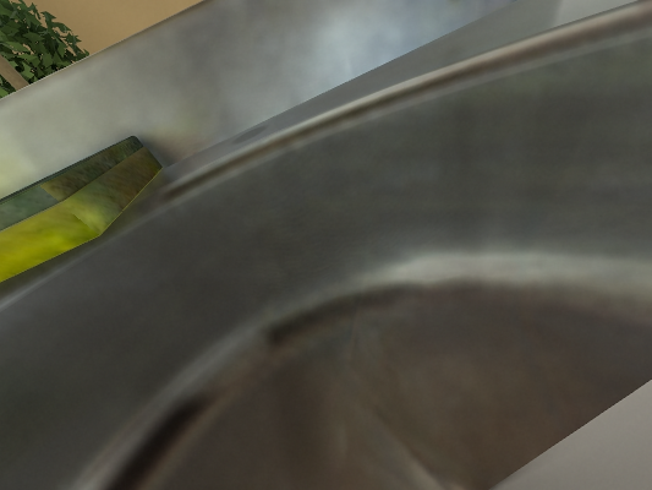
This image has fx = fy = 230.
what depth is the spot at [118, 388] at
10.5 centimetres
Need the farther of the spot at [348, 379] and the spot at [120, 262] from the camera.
the spot at [348, 379]
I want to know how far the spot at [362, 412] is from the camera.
10.6 centimetres
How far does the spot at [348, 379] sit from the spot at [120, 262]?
11.5 centimetres
